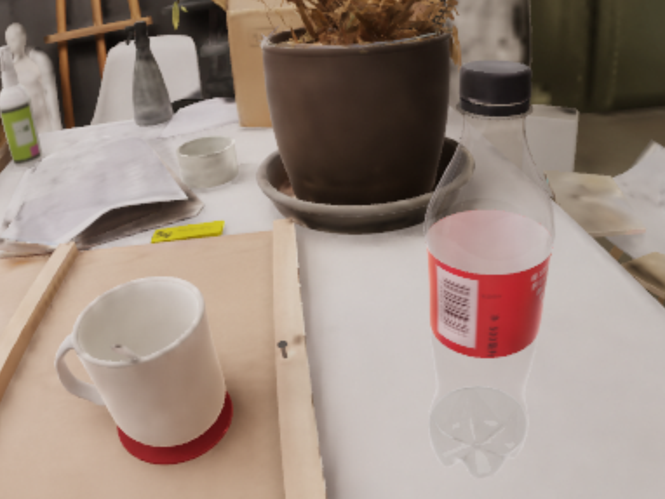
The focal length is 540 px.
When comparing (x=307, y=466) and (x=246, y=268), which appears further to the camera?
(x=246, y=268)

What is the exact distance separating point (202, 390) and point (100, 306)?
0.298 ft

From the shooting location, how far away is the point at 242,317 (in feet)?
1.540

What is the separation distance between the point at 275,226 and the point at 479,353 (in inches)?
13.99

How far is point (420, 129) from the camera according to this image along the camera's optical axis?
55.8 centimetres

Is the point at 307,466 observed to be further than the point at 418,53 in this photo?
No

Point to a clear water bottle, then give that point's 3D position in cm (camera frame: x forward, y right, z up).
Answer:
(497, 256), at (21.5, 6.7, -0.3)

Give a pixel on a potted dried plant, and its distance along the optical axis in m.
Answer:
(317,82), 0.519 m

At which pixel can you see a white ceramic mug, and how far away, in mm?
[187, 359], 309 mm

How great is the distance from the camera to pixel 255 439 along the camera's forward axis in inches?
13.80

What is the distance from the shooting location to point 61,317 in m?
0.486

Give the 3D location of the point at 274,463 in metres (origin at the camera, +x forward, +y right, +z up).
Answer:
(0.332, -0.041, -0.138)

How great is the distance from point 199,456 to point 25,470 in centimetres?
13.5

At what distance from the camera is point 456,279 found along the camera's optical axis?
231 mm

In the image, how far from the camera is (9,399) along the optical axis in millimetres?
390

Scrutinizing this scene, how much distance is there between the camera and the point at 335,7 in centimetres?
54.3

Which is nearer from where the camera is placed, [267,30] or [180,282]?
[180,282]

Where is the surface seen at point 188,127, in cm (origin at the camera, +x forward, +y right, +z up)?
(98.0, -27.5, 22.2)

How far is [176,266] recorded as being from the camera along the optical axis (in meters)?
0.551

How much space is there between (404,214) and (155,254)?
275 mm

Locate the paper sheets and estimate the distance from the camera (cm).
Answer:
[96,200], 67.2 cm
